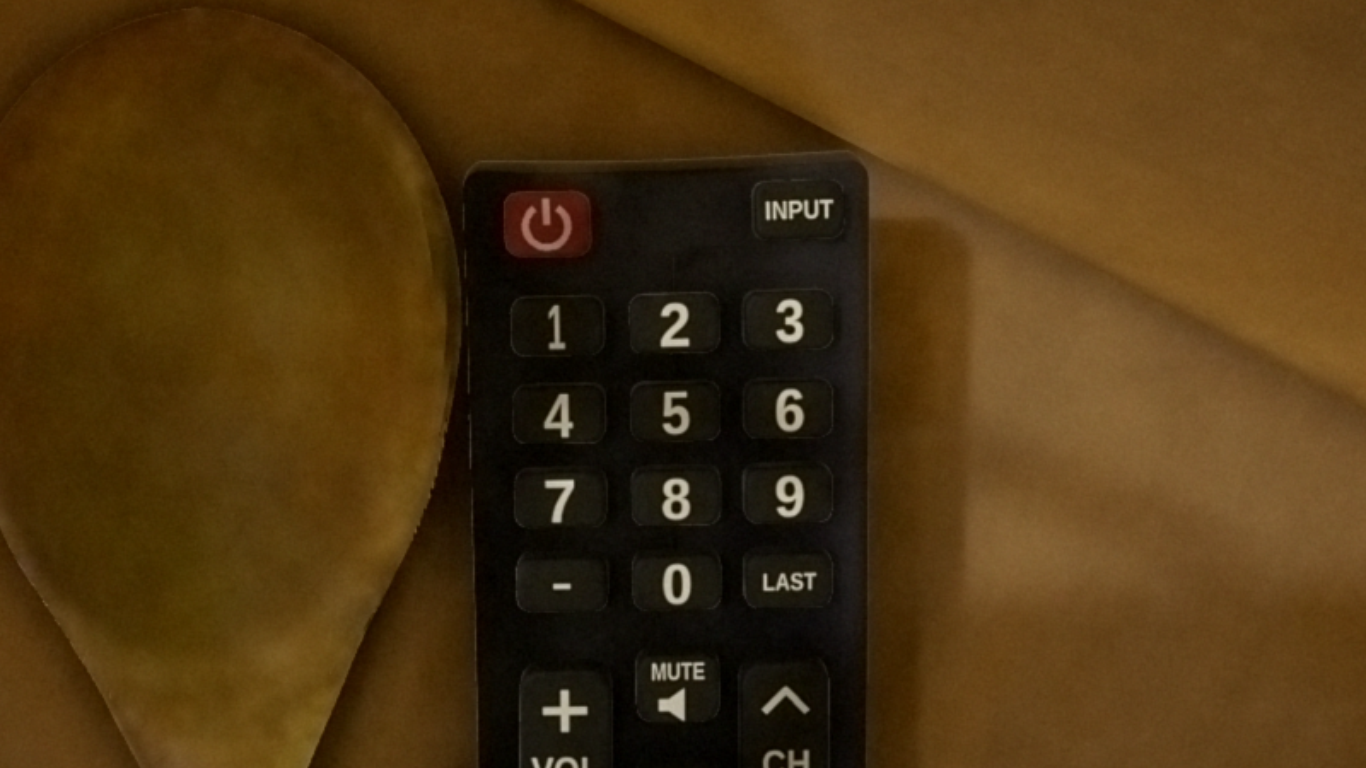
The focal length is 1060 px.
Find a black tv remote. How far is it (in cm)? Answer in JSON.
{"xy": [659, 338], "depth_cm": 10.8}
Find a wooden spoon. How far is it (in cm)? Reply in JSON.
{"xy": [245, 502], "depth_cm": 12.7}
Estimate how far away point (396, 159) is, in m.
0.125
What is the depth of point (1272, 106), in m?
0.090
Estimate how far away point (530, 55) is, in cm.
14.2
